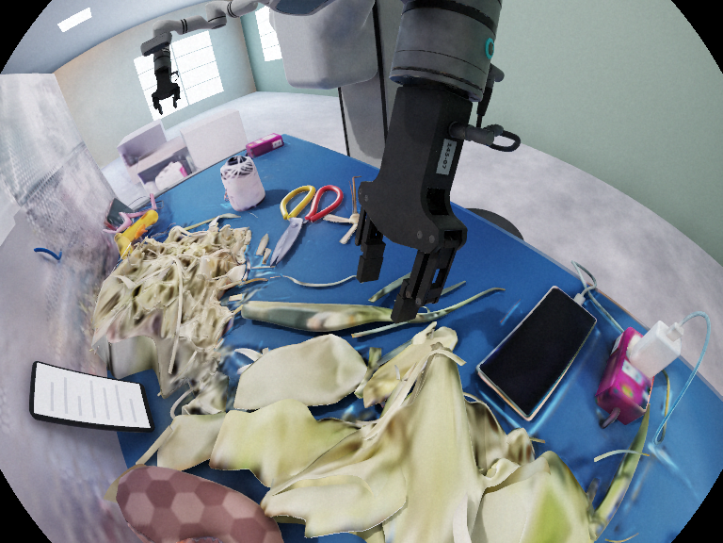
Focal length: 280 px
Figure out whether the broad pale husk at (320, 359) or the spot at (419, 68) is nearer the camera.
the spot at (419, 68)

From the camera, how far is the long green rolled husk at (329, 320)?
11.7 inches

What's the distance to the spot at (621, 408) from the camera position?
7.0 inches

I want to know how far the spot at (489, 14) is from the camera.
3.7 inches

Taking depth into account, what's the distance between the spot at (489, 14) and the spot at (506, 370)?
11.4 inches

The spot at (265, 320) vs the spot at (506, 370), which is nearer the lens?
the spot at (506, 370)

Work out how far the long green rolled husk at (329, 320) is from the broad pale husk at (320, 359).
1.7 inches

Who's closer to the camera, the spot at (262, 358) or the spot at (406, 416)?
the spot at (406, 416)

